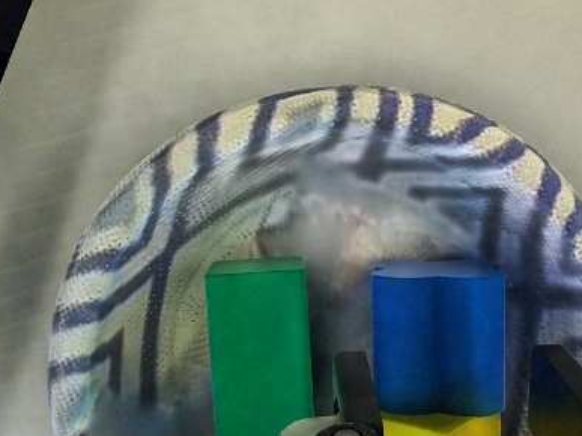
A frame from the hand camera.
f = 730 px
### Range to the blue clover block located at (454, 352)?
~0.188 metres

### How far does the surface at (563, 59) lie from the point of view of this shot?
~0.212 metres

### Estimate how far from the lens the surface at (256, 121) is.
~0.177 metres

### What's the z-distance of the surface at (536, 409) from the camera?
~0.162 metres

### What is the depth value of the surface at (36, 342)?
~0.222 metres

